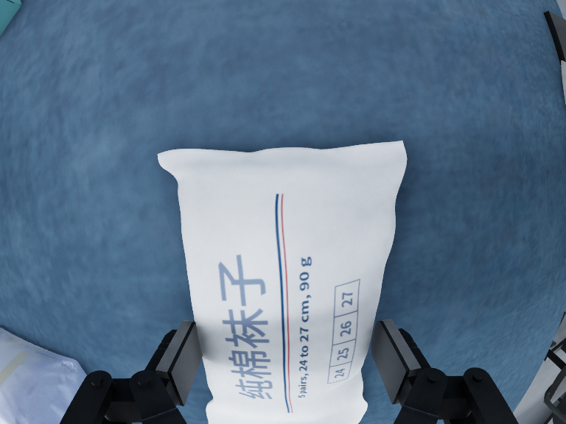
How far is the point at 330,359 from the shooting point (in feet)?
0.342

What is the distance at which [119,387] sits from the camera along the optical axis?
66mm

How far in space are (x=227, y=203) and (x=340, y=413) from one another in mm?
167

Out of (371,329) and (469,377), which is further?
(371,329)

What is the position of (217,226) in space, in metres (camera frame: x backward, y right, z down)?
(-0.094, -0.024, 0.005)

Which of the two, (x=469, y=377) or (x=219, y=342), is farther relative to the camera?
(x=219, y=342)

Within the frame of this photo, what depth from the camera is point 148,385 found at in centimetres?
6.6

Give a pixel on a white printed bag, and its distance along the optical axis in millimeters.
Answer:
(286, 297), 97 millimeters

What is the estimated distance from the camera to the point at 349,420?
0.477 feet

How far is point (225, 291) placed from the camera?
0.321 feet

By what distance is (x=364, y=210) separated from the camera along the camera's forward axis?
96mm

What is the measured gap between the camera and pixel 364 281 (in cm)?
10.1

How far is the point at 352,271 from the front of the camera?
0.098 meters

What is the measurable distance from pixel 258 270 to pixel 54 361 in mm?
237

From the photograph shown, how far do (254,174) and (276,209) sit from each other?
0.055ft

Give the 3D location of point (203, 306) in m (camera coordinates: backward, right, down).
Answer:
(-0.101, -0.034, 0.040)

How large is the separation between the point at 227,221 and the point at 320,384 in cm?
9.3
